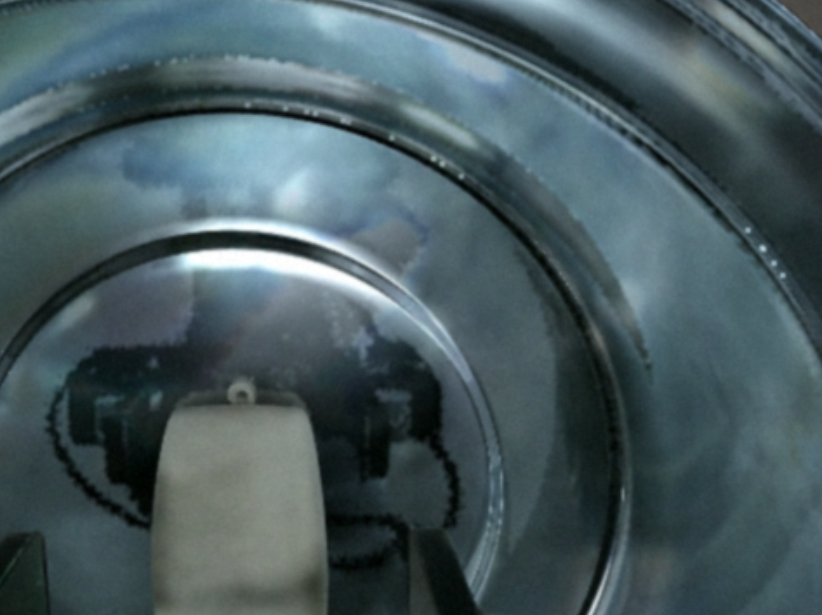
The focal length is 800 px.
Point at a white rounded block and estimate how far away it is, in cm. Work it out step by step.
Location: (237, 522)
Endpoints: (151, 529), (324, 529)
Apparent span = 324 - 151 = 173 px
Actual span ≈ 3.5 cm
Distance from the camera = focal length · actual span / apparent span = 800 · 3.5 / 173 = 16.2 cm
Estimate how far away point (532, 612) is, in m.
0.204
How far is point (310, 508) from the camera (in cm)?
16.4
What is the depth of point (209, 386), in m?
0.189
